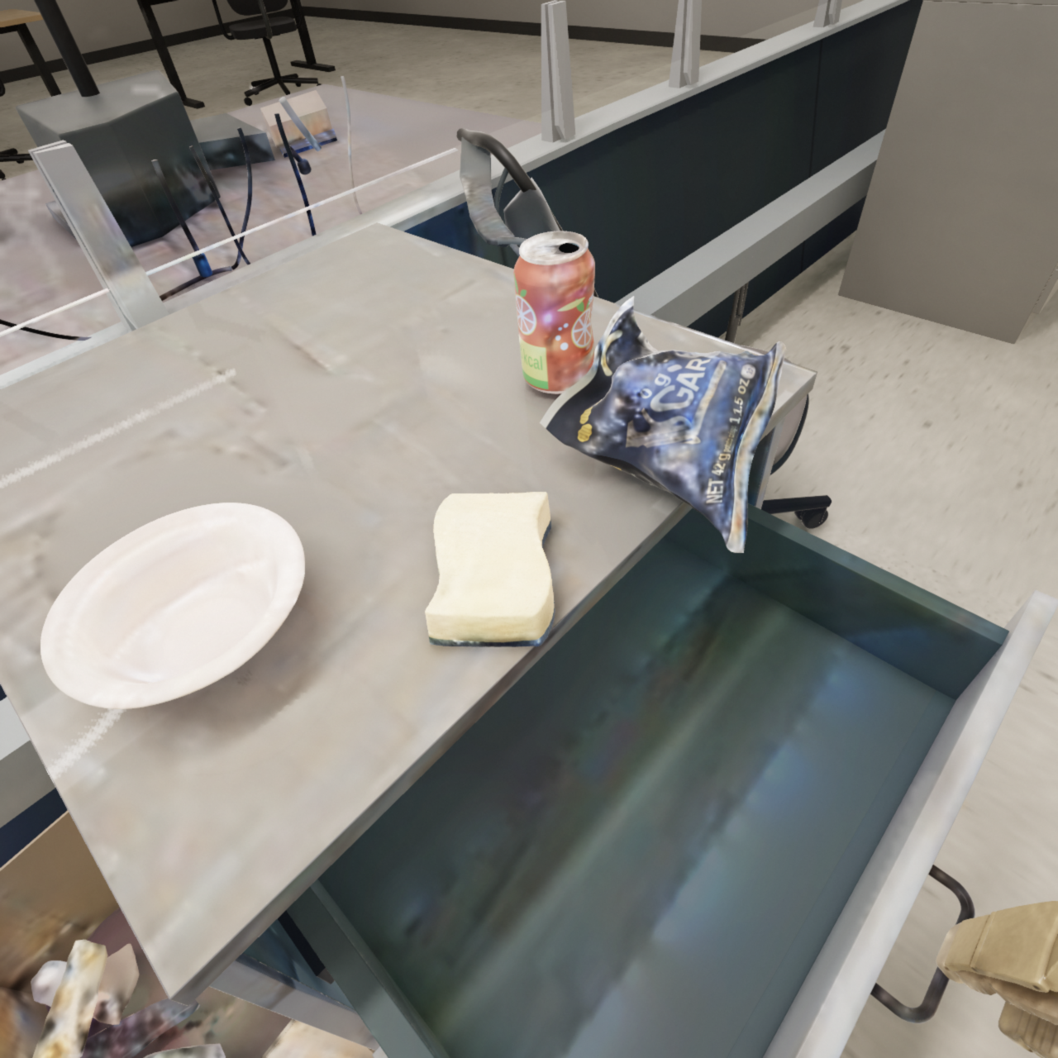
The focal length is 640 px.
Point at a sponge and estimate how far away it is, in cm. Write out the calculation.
Location: (509, 542)
Endpoints: (439, 571), (549, 568)
Size in the image = √((549 - 439)² + (571 - 568)²) = 110 px
Real size ≈ 6.9 cm
Distance = focal length · real size / size in the image = 640 · 6.9 / 110 = 40.1 cm
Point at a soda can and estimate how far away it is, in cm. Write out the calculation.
Location: (547, 360)
Endpoints: (554, 231), (554, 393)
Size in the image = 393 - 231 = 162 px
Real size ≈ 12.9 cm
Distance = focal length · real size / size in the image = 640 · 12.9 / 162 = 51.0 cm
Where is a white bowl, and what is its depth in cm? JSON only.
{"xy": [173, 575], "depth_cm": 42.9}
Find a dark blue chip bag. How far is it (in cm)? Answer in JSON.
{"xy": [653, 401], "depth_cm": 41.7}
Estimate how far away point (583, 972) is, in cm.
46.4
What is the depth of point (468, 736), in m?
0.596
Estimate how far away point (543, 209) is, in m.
1.106
